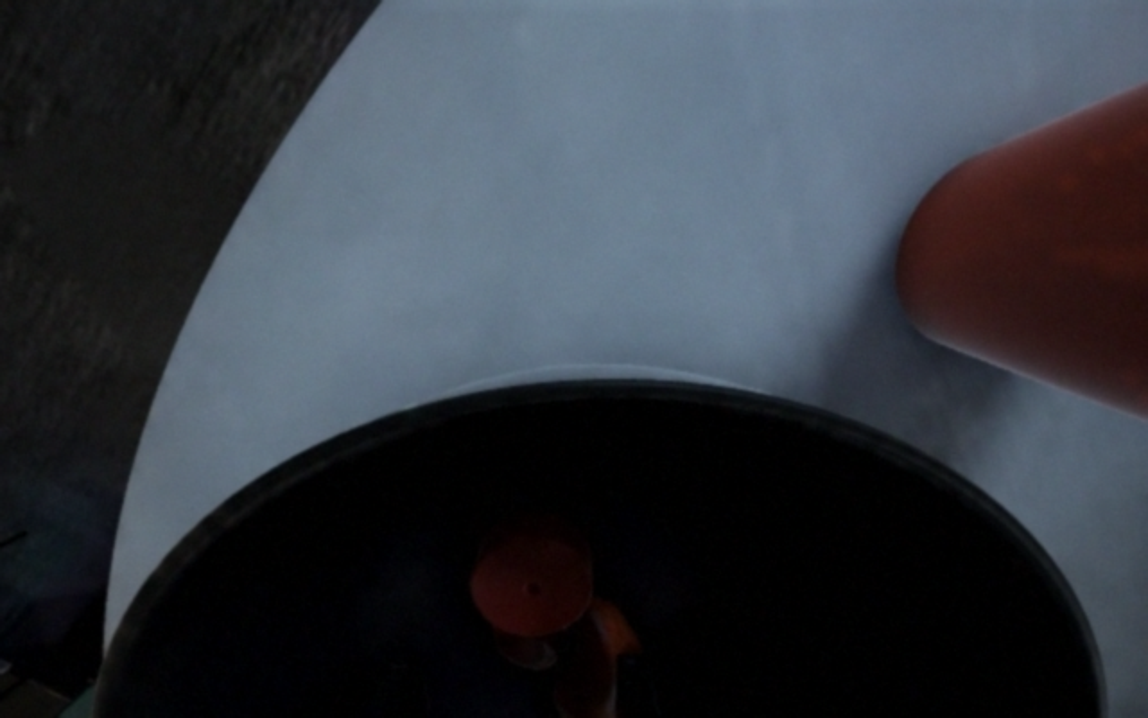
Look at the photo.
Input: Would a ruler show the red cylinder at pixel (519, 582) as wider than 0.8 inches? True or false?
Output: True.
